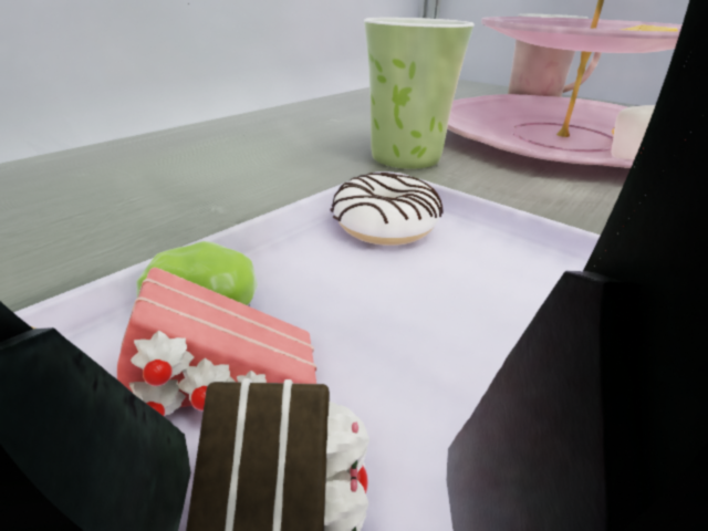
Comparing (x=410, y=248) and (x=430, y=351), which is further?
(x=410, y=248)

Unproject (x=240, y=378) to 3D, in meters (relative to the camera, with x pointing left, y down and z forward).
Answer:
(0.039, 0.039, 0.151)

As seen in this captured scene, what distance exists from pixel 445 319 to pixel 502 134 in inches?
13.29

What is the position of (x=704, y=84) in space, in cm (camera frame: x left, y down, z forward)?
(-2.3, -1.2, 2.9)

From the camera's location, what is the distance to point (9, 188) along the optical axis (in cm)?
32.4

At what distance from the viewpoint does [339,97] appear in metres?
0.630

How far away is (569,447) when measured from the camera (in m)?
0.042

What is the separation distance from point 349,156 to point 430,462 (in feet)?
1.036

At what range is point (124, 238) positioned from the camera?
0.265 meters

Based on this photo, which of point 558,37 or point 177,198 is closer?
point 177,198

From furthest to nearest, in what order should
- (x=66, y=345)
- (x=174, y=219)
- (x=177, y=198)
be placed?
(x=177, y=198) > (x=174, y=219) > (x=66, y=345)

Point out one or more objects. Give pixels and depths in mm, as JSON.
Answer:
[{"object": "green mug", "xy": [419, 125], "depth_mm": 356}]

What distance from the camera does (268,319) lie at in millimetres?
177

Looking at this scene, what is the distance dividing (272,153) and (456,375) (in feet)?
0.995

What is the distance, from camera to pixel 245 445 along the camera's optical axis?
0.344 feet

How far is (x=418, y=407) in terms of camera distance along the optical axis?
0.525 ft

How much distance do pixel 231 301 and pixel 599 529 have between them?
0.495ft

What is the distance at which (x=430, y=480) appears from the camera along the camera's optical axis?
0.136 meters
